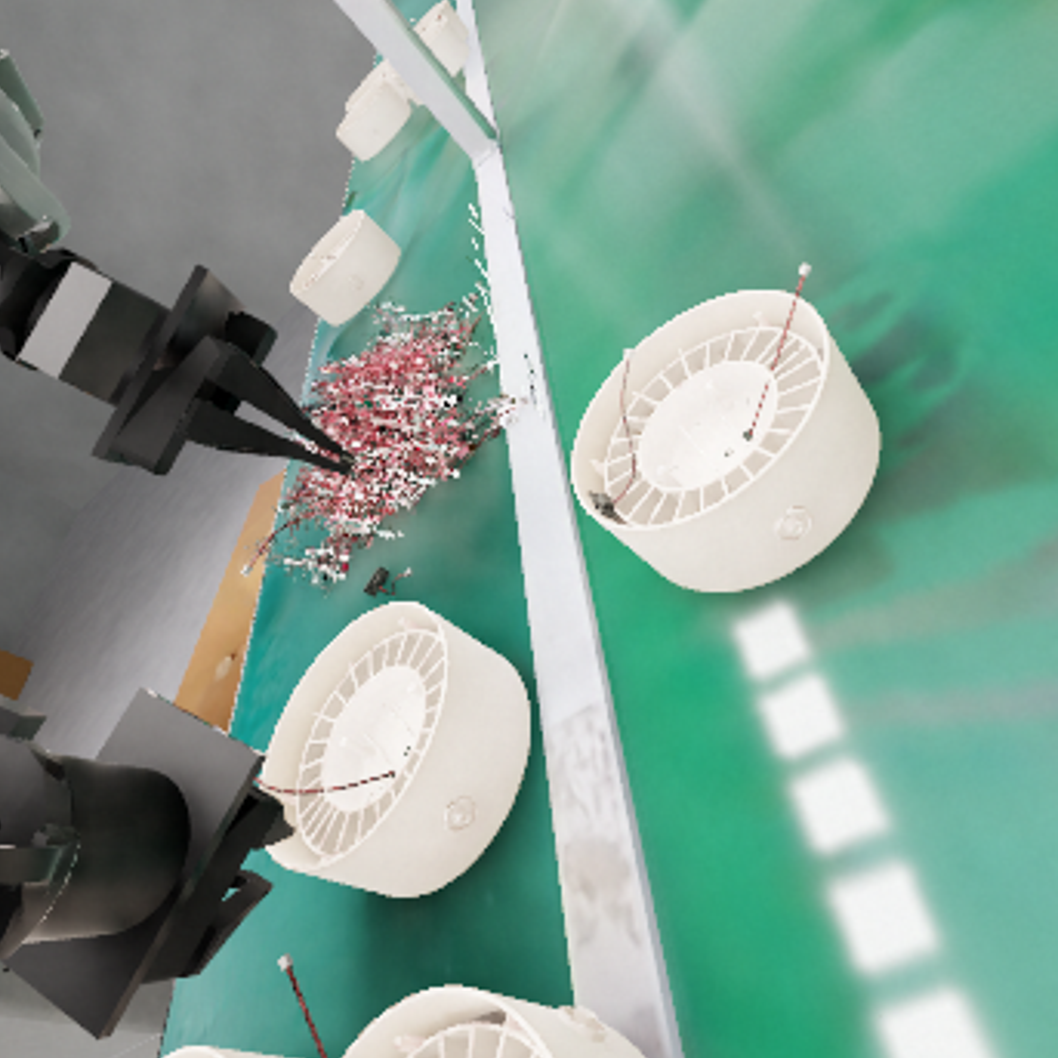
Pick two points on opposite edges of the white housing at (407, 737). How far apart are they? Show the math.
Real size ≈ 13.0 cm
Edges: (336, 881), (462, 629)
Apparent size = √((462 − 336)² + (881 − 629)²) = 282 px
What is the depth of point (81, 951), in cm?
27.1
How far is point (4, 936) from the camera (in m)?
0.21
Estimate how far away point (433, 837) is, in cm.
35.6
